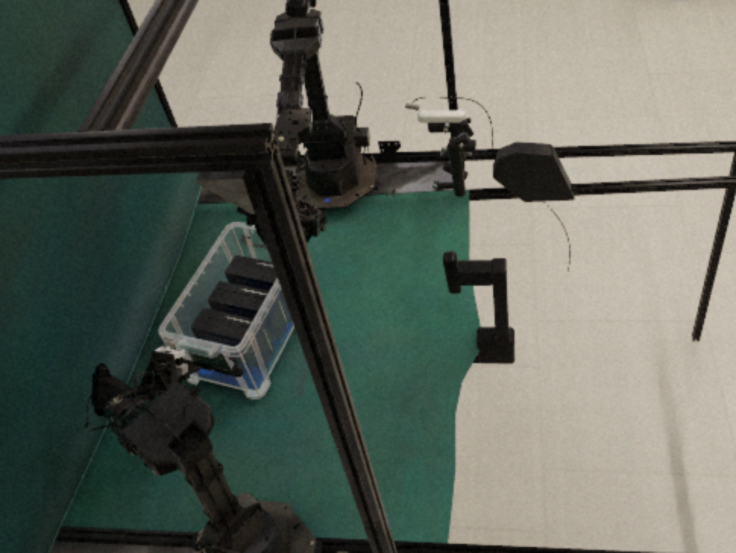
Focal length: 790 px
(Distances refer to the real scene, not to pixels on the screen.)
distance between the spot at (x=283, y=184) and the spot at (x=358, y=275)	125 cm
camera distance the spot at (x=358, y=275) minus the spot at (x=283, y=184)	125 cm
proximity winner the spot at (x=172, y=407) vs the spot at (x=349, y=342)	the spot at (x=172, y=407)
the spot at (x=172, y=407) → the spot at (x=349, y=342) length	65 cm
